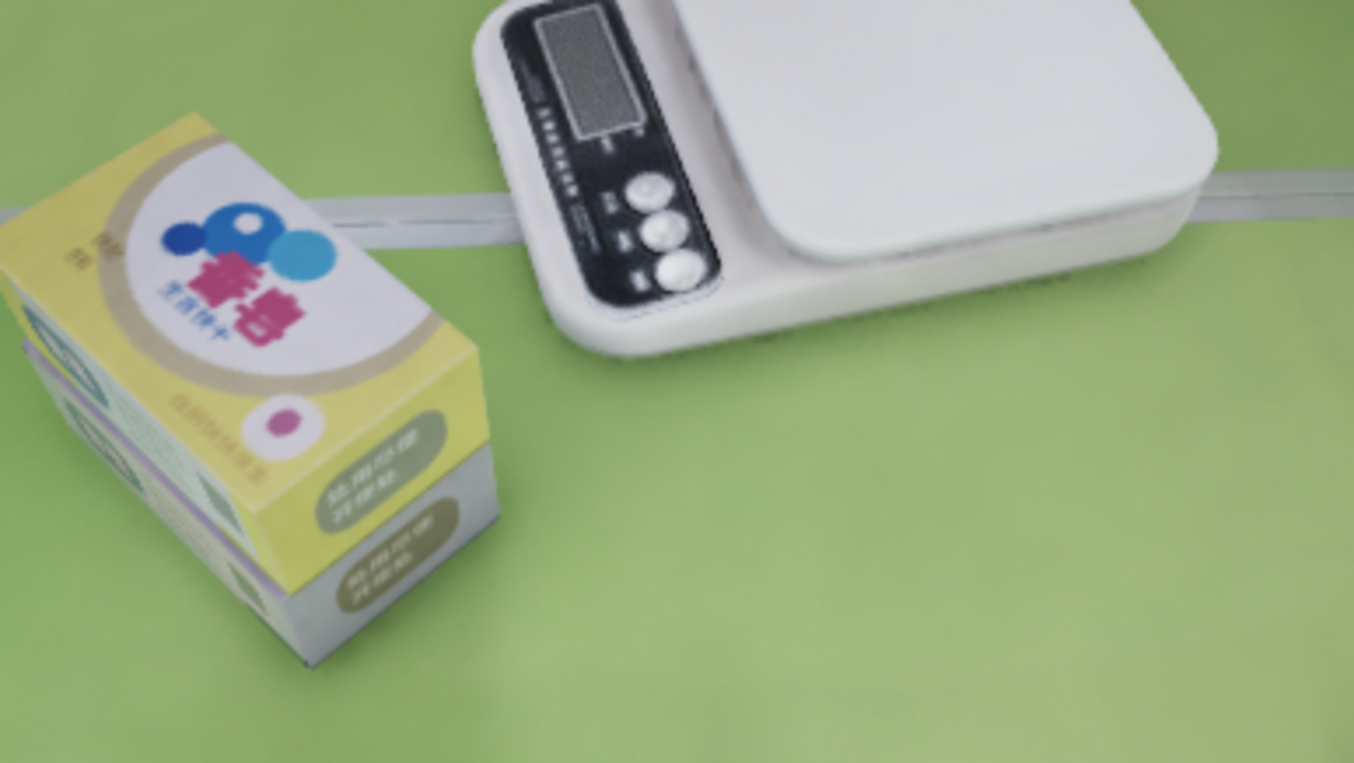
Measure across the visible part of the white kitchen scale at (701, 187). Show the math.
Physical size ~ 19.2 cm
Opposite edges: (507, 176), (1161, 45)
Size in pixels = sqrt((1161 - 507)**2 + (176 - 45)**2) = 667 px
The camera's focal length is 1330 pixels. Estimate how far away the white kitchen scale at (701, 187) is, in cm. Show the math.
Depth = focal length * physical size / size in pixels = 1330 * 19.2 / 667 = 38.3 cm
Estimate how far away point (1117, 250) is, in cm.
37.6
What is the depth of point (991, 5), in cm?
39.3
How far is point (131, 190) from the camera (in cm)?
29.3
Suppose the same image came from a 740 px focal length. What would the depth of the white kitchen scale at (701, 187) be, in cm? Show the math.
Depth = focal length * physical size / size in pixels = 740 * 19.2 / 667 = 21.3 cm
